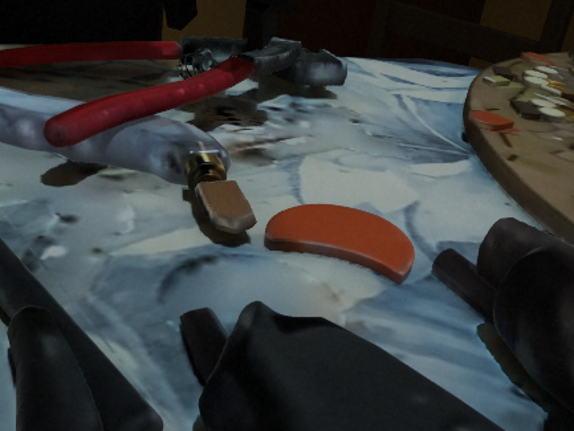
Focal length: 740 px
(1) what is distance of the red handled tile nippers at x=72, y=126 to the camera
Give it in centimetres. Just the number.
Solution: 24.5
(2) Please determine how far apart the clear glass cutter at x=198, y=157 and the red handled tile nippers at x=72, y=126 are. Give it in centimetres. Just the number.
Solution: 4.4
(3) I need the depth offset of the spot at x=518, y=114 relative to the clear glass cutter at x=198, y=157, please. Give it in centimetres. Just the number.
Solution: 11.9
(4) Compute the depth of the spot at x=15, y=25 in camera coordinates. Give it in centimetres. Just the number.
Solution: 44.2
(5) How far is the spot at x=15, y=25 located from the spot at x=566, y=65, in centimetres? Just the number.
Solution: 36.2
(6) Is it the case that the spot at x=558, y=202 is closer to the camera than the spot at x=203, y=345?
Solution: no
(7) what is distance of the spot at x=393, y=429 to the camera
Give it in centimetres. Just the number.
Solution: 14.5
(8) How far from the camera would you say the spot at x=566, y=65 is, in centimetres? Just the number.
Solution: 50.6
